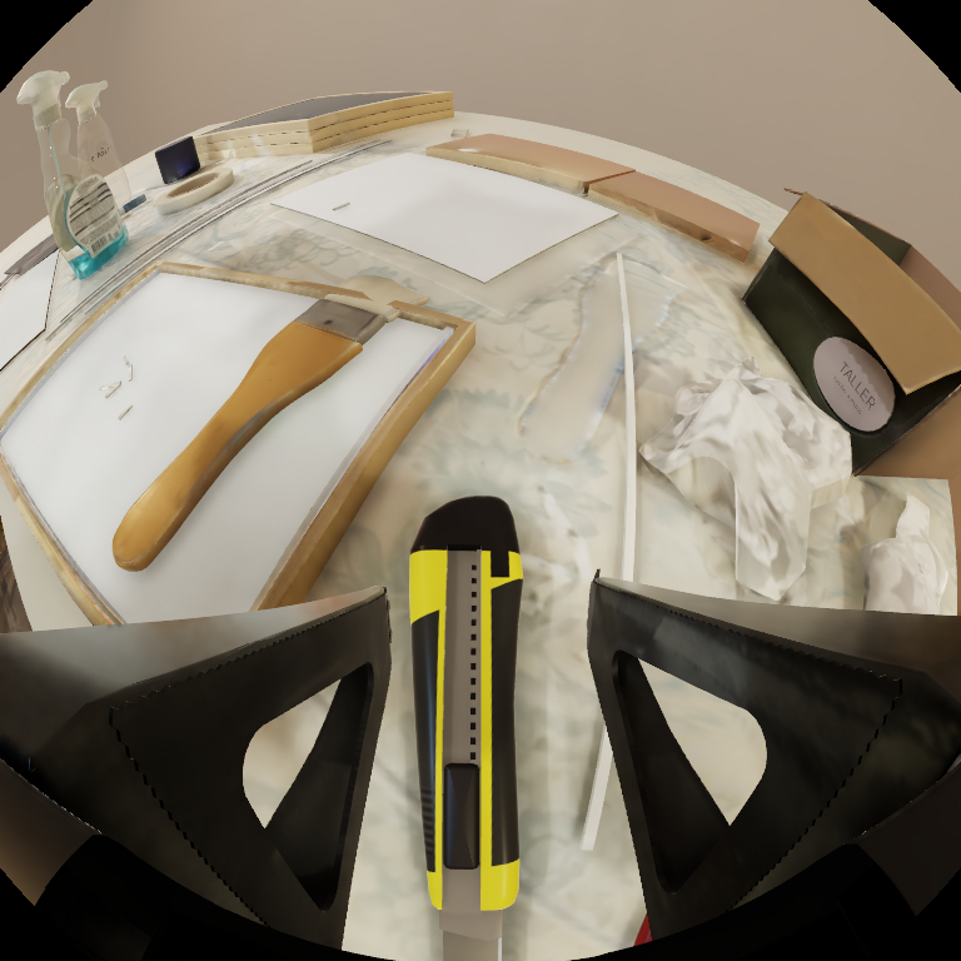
Prompt: Before grasping, in my camera's picture, do I need to go up or down to point straight at the crumpled white tissue at (732, 424)?
Response: up

Prompt: Before grasping, in my camera's picture, do I need to go up or down to point straight at the white rectangular sheet at (494, 230)?
Response: up

Prompt: Before grasping, in my camera's picture, do I need to go up or down to point straight at the spot at (49, 419)?
Response: up

Prompt: Before grasping, in my camera's picture, do I need to go up or down to point straight at the flat brush at (328, 329)?
Response: up

Prompt: Before grasping, in my camera's picture, do I need to go up or down to point straight at the spot at (807, 243)?
Response: up

Prompt: Which way should the end effector shift to line up with the wooden framed white board at (332, 529), left or right?
Response: left

Prompt: In gripper-forward terms, how far away is the spot at (49, 419) from the tips? In m, please.
Response: 0.102

Prompt: how far is the spot at (64, 491) in front of gripper along the direction its pointing
In m, please.
Response: 0.067

